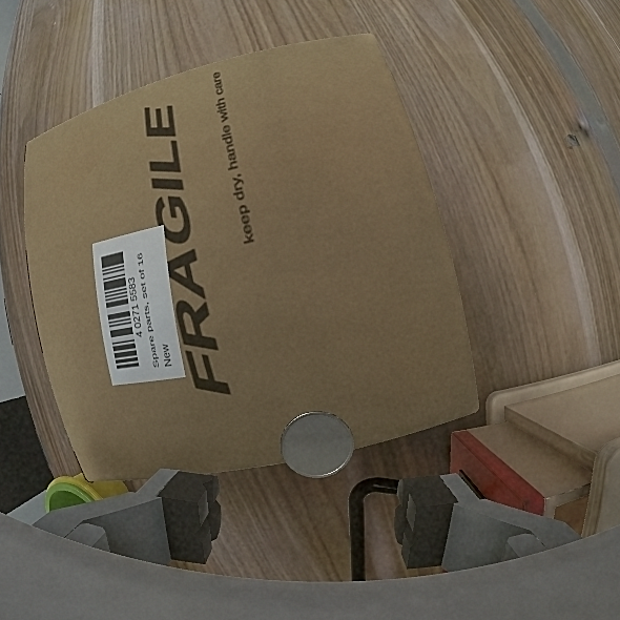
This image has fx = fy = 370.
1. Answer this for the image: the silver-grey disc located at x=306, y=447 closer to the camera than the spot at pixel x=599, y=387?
Yes.
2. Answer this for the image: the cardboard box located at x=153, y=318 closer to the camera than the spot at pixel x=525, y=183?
Yes.
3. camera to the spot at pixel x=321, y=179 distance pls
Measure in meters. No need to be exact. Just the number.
0.11
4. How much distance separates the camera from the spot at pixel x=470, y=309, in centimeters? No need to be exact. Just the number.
20
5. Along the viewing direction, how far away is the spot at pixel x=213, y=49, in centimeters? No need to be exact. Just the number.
20
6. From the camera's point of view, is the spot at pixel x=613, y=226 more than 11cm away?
Yes.
